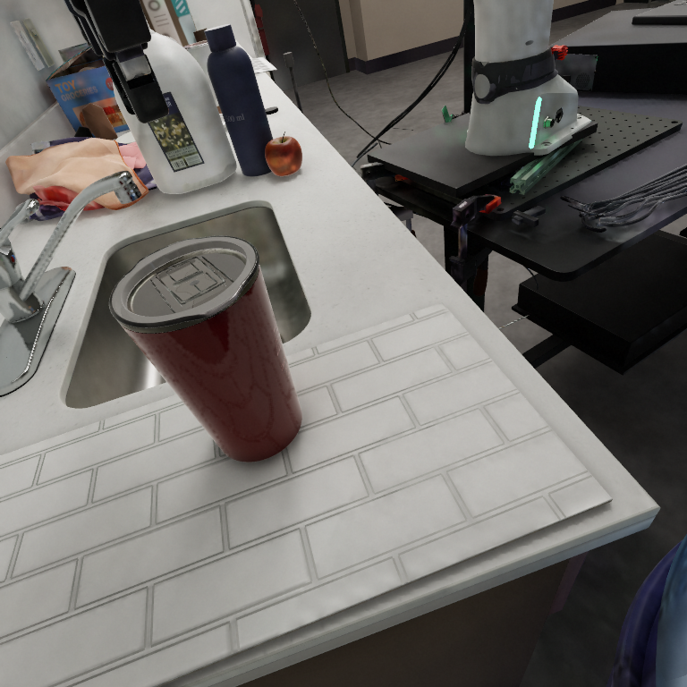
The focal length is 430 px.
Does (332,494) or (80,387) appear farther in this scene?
(80,387)

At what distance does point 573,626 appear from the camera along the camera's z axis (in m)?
0.931

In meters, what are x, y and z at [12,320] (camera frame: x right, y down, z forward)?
(-0.394, -0.027, 0.518)

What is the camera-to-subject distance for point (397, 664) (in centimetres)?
35.6

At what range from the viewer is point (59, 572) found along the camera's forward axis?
0.287 metres

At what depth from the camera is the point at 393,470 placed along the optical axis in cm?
29.6

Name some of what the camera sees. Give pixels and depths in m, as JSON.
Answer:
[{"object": "dark blue bottle", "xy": [233, 72], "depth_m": 0.679}, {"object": "dark red tumbler", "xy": [225, 351], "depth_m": 0.245}]

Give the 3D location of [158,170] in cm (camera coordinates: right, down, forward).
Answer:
(-32.3, -30.2, 75.9)

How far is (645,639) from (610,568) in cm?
79.8

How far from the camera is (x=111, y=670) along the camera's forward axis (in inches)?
9.41

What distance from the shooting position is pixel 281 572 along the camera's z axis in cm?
26.0

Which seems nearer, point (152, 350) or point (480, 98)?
point (152, 350)

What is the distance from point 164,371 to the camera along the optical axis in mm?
255

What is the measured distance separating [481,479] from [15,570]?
1.045 feet

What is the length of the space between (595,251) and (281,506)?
0.530 m

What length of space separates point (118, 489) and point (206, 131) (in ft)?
2.050

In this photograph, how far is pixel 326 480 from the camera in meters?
0.300

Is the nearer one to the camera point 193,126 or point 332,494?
point 332,494
